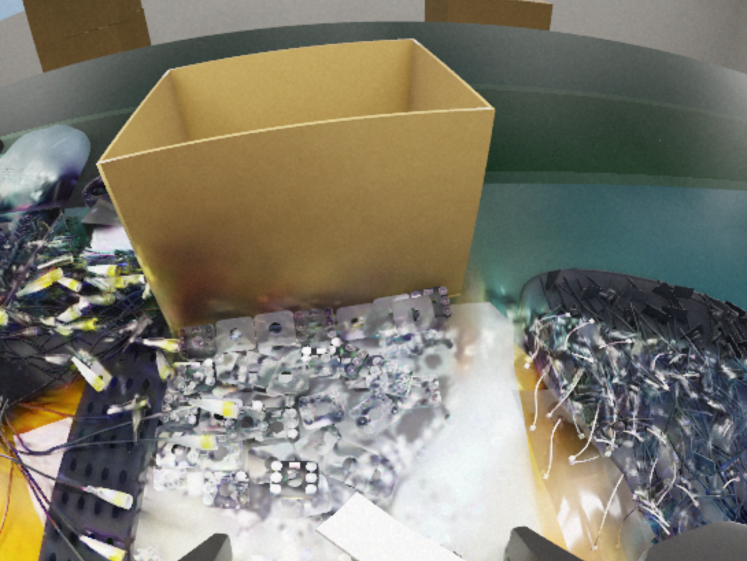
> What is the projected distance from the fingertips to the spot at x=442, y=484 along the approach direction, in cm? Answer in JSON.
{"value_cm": 24.3}
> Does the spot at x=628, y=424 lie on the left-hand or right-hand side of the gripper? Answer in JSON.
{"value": "right"}
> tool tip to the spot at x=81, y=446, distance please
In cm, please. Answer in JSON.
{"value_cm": 39.2}
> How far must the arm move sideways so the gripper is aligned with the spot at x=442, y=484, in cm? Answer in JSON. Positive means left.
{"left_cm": -8.0}
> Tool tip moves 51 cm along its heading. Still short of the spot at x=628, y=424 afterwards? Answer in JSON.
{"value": false}
